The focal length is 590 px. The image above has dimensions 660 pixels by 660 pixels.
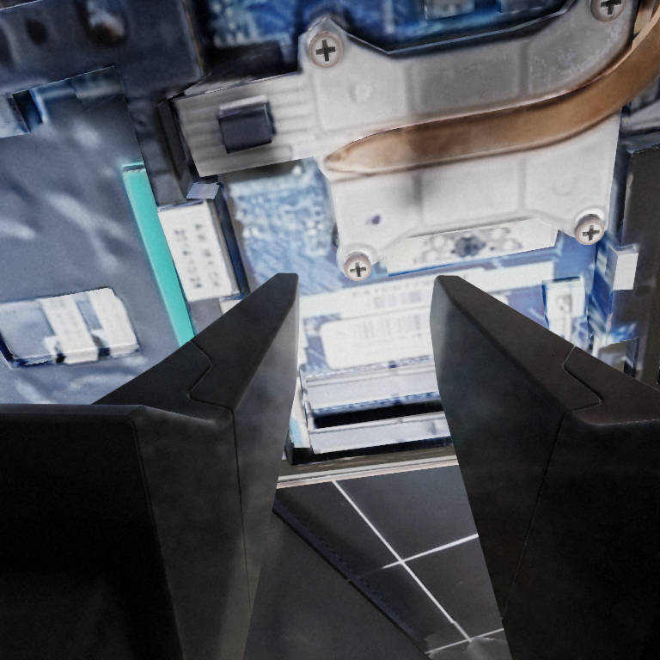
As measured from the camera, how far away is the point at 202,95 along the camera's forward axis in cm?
11.4

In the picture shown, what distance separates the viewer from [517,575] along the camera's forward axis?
0.249 ft

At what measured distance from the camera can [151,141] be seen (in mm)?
117

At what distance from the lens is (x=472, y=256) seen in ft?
0.45

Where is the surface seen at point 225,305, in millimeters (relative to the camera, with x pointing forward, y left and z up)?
(135, 24, 6)

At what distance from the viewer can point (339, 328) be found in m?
0.15

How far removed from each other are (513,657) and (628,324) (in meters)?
0.09

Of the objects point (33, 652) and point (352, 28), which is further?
point (352, 28)

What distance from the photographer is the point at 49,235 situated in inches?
5.43

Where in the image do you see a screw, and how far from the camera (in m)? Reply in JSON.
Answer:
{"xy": [356, 265], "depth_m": 0.133}

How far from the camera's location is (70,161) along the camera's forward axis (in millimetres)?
129

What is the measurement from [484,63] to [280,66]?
4.0 centimetres

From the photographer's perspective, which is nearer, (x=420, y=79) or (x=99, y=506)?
(x=99, y=506)

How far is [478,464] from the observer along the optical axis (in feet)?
0.29

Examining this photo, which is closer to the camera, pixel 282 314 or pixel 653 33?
pixel 282 314

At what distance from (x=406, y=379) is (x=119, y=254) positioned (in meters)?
0.08

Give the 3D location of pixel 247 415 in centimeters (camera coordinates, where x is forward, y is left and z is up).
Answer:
(6.8, 1.0, -1.0)

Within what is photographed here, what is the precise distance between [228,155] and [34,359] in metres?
0.08
